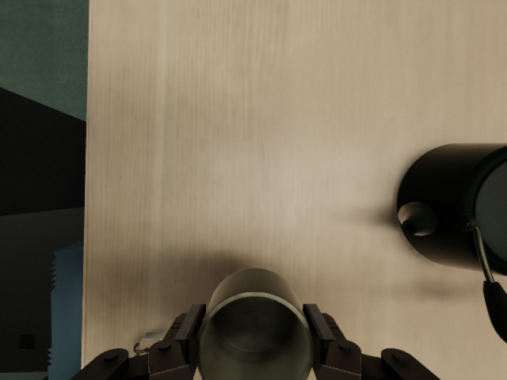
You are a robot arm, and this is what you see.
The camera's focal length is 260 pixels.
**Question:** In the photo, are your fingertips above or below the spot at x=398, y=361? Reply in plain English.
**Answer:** In the photo, the fingertips are above the spot at x=398, y=361.

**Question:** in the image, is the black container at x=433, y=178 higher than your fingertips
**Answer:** Yes.

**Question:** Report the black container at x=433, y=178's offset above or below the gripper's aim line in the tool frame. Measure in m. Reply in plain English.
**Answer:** Approximately 0.081 m up.

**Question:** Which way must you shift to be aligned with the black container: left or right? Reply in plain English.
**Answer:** That's right.

